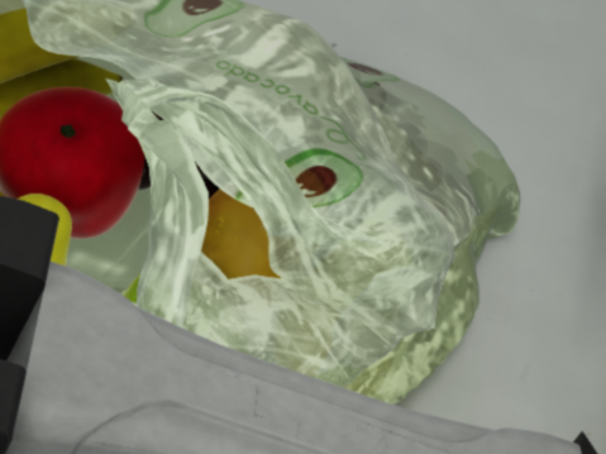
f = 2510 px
<question>depth from camera for pixel (90, 170)</question>
<answer>Roughly 48.0in.</answer>
<question>depth from camera for pixel (505, 39)</question>
<answer>Roughly 55.4in.</answer>
<question>depth from camera for pixel (24, 202)</question>
<answer>Roughly 29.9in.</answer>
<question>depth from camera for pixel (487, 409)</question>
<answer>Roughly 47.7in.</answer>
<question>depth from camera for pixel (146, 444)</question>
<answer>Roughly 28.7in.</answer>
